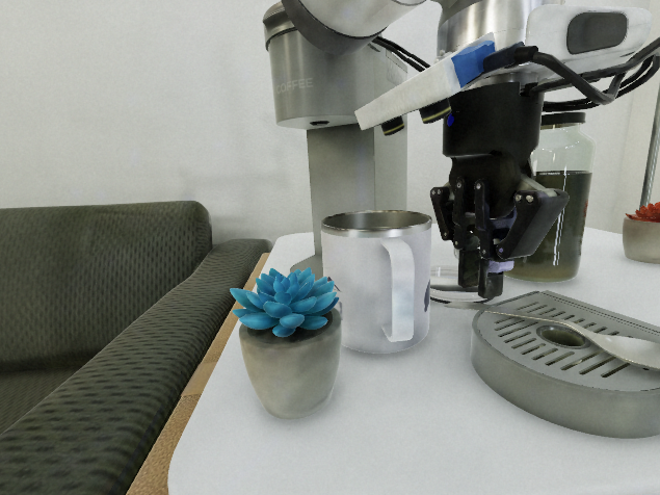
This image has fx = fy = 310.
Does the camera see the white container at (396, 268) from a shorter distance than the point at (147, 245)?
yep

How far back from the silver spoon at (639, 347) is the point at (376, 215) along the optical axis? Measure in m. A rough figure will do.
about 0.11m

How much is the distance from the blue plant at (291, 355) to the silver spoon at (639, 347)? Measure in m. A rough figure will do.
about 0.20m

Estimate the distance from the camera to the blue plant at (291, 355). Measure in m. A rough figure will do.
about 0.16m

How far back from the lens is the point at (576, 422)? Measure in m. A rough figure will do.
about 0.16m

